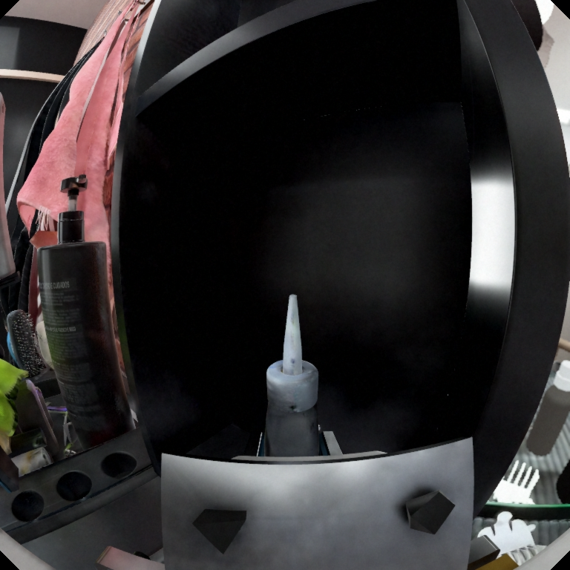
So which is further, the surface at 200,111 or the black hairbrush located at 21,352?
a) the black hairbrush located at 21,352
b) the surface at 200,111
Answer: a)
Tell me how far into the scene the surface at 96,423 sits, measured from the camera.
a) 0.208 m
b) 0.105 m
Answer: a)
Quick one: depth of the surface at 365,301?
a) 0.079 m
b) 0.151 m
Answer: b)
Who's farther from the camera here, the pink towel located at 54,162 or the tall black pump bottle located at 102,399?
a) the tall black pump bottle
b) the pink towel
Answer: b)
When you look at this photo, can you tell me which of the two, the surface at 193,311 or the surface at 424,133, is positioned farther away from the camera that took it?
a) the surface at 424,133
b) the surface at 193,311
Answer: b)
